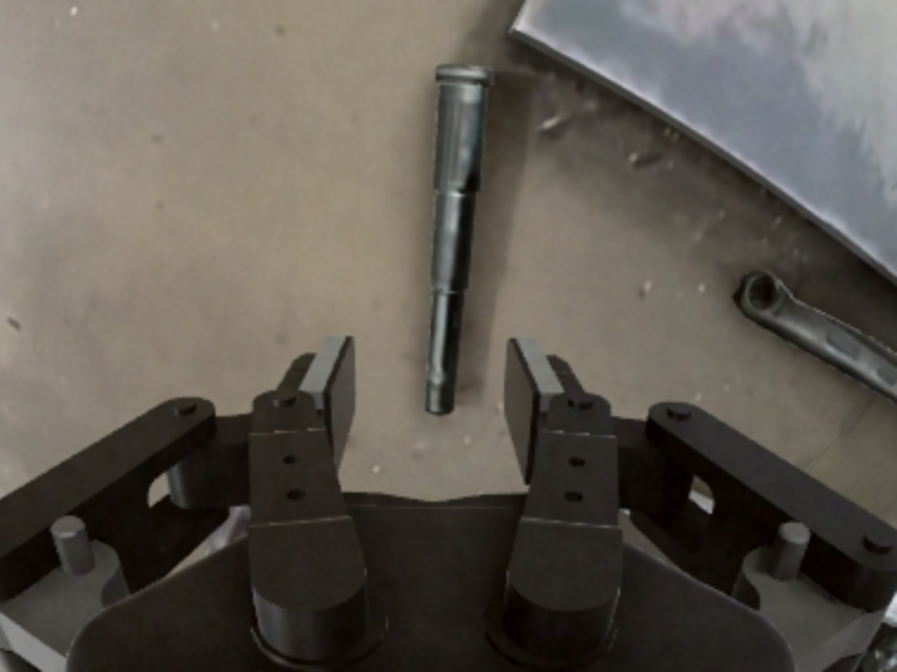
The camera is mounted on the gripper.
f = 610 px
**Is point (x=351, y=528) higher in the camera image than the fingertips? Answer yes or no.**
no

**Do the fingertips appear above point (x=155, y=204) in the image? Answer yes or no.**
no

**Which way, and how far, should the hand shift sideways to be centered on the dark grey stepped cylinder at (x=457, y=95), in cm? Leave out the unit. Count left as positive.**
-1.2

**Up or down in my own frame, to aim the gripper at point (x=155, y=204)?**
up

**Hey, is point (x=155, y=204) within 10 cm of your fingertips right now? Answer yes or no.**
no

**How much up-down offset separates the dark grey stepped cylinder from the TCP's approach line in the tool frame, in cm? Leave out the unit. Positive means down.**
-7.5

